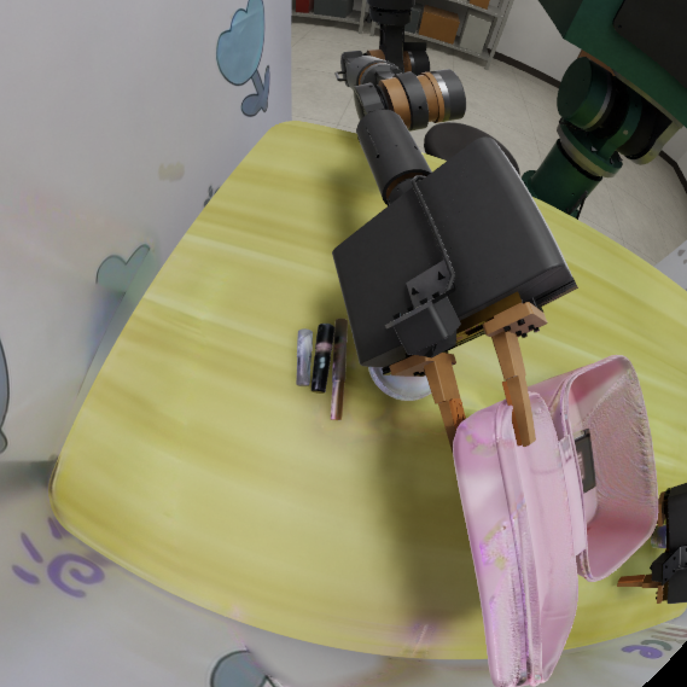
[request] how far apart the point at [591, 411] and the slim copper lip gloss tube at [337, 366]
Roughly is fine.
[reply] 28 centimeters
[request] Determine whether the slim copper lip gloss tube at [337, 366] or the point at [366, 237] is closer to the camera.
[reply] The point at [366, 237]
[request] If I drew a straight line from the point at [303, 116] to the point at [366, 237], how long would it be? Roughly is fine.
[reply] 170 centimeters
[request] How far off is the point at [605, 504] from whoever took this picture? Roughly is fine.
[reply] 28 centimeters
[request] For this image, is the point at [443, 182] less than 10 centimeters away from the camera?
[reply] No
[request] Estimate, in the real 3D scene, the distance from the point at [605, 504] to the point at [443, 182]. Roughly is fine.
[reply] 38 centimeters
